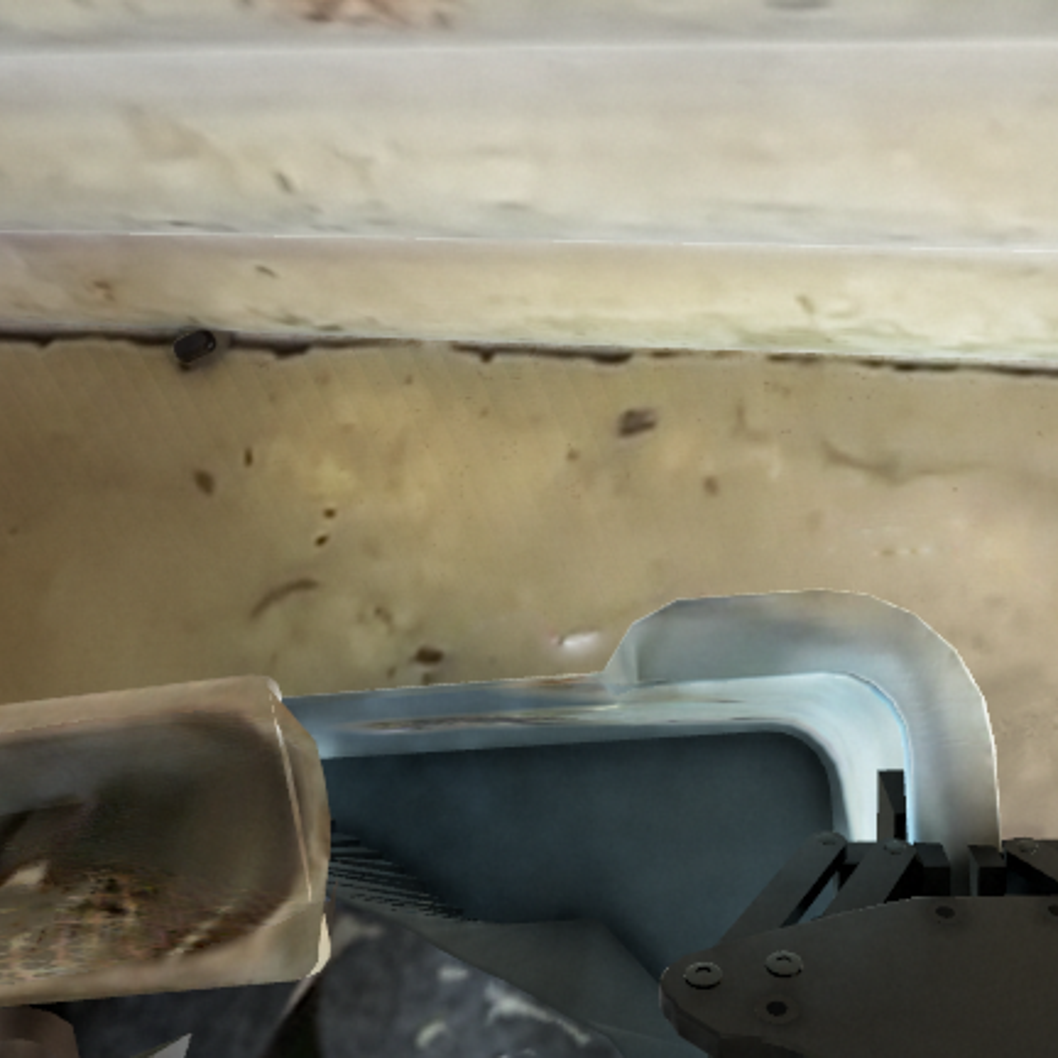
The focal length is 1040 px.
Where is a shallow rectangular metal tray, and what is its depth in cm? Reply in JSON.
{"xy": [52, 841], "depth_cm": 19.9}
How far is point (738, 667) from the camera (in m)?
0.175
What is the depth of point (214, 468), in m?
0.335
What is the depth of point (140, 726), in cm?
19.3
